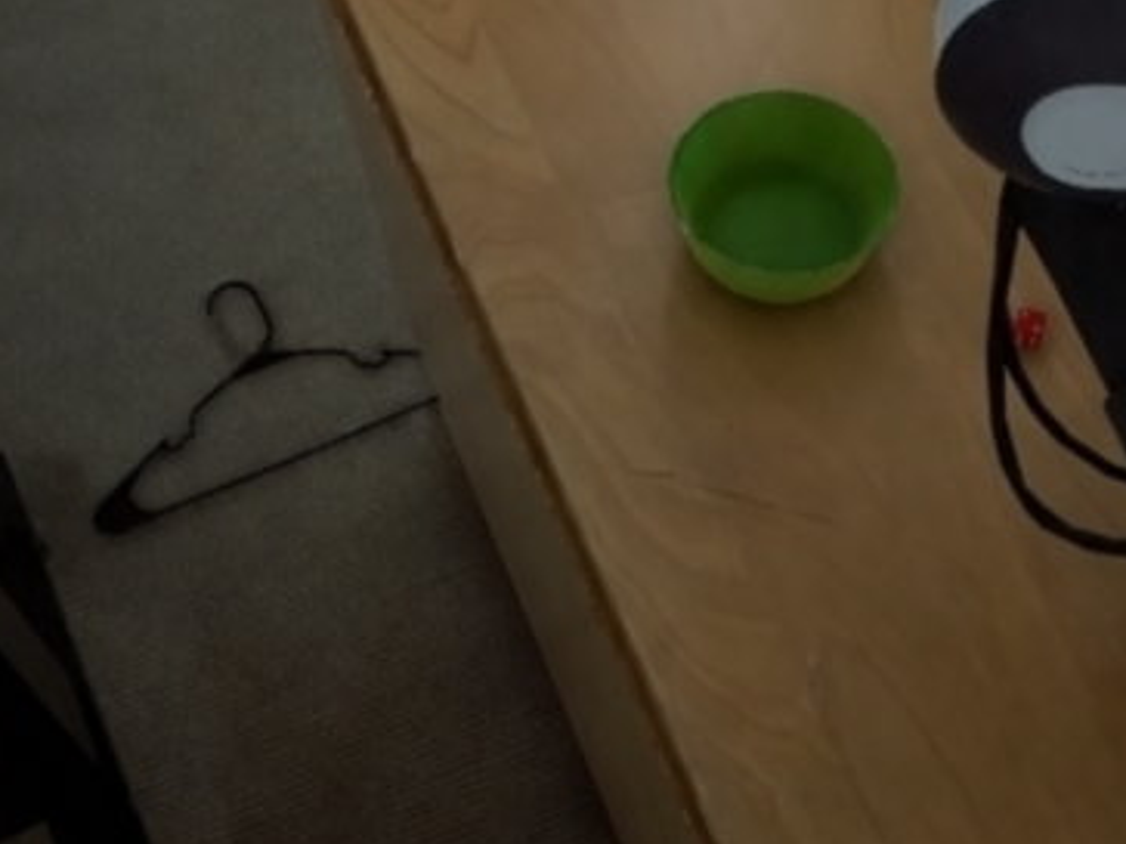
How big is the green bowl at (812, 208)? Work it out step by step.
Actual span ~ 11.8 cm
Opposite edges: (739, 95), (835, 287)
Span in pixels = sqrt((835 - 739)**2 + (287 - 95)**2) = 215 px
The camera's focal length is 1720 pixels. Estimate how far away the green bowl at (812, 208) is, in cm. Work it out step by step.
Distance from the camera = focal length * actual span / span in pixels = 1720 * 11.8 / 215 = 94.4 cm
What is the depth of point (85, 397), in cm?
176.3
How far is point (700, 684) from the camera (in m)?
0.812
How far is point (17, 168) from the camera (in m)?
1.903
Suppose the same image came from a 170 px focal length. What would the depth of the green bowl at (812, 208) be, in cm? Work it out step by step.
Distance from the camera = focal length * actual span / span in pixels = 170 * 11.8 / 215 = 9.3 cm
